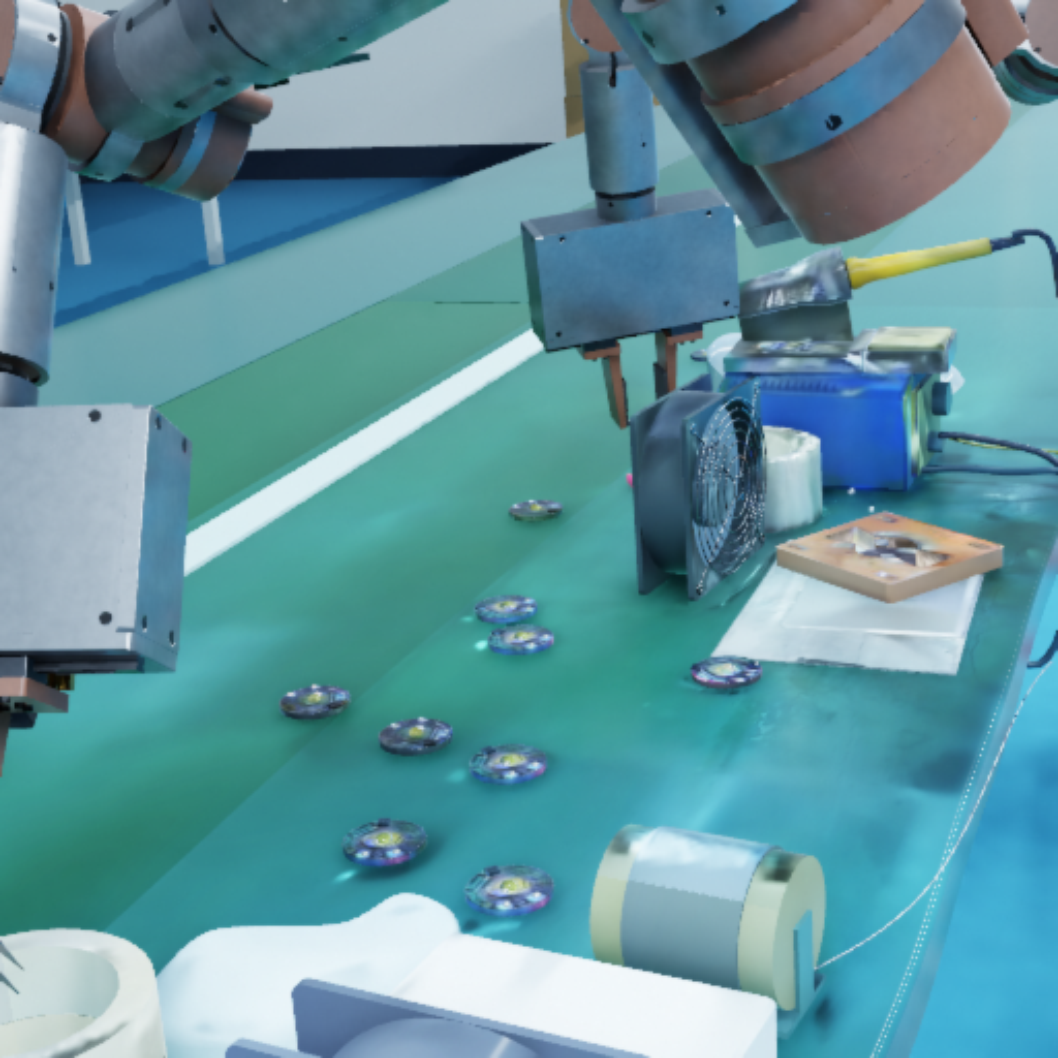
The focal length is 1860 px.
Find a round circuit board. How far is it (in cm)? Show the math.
Location: (525, 883)
Edge pixels: (465, 891), (553, 891)
Size in pixels = 553 - 465 = 88 px
Real size ≈ 4.0 cm
Depth = focal length * real size / size in pixels = 1860 * 4.0 / 88 = 84.5 cm
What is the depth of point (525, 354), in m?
1.877
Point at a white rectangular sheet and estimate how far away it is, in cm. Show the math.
Location: (782, 610)
Edge pixels: (744, 609), (969, 624)
Size in pixels = sqrt((969 - 744)^2 + (624 - 609)^2) = 225 px
Real size ≈ 13.6 cm
Depth = focal length * real size / size in pixels = 1860 * 13.6 / 225 = 112.4 cm
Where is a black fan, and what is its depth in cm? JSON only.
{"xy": [703, 430], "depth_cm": 116.5}
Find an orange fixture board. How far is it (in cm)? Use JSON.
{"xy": [922, 556], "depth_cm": 119.8}
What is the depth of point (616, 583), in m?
1.224
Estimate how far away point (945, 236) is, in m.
2.373
